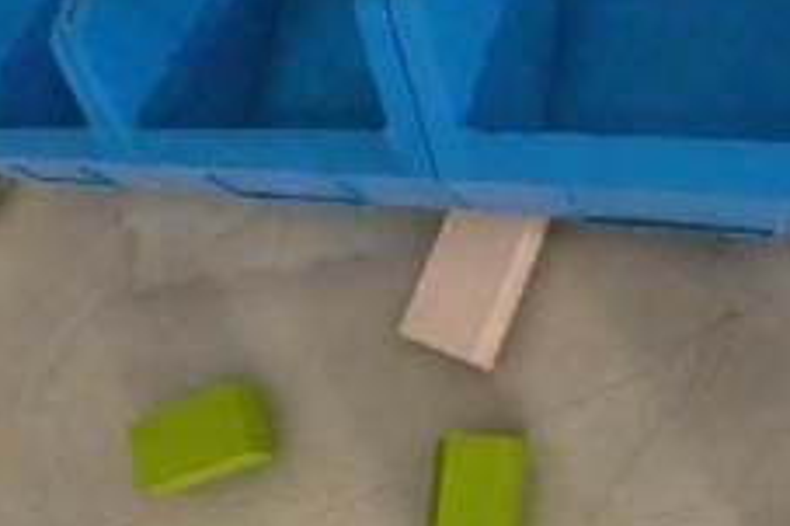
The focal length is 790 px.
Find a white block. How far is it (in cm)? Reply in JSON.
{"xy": [471, 266], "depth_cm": 27.8}
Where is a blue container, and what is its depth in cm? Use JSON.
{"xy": [283, 92], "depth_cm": 38.2}
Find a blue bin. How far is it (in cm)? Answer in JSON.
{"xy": [600, 8], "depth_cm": 31.0}
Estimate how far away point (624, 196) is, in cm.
23.1
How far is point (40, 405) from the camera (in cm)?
40.4
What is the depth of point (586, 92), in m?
0.30
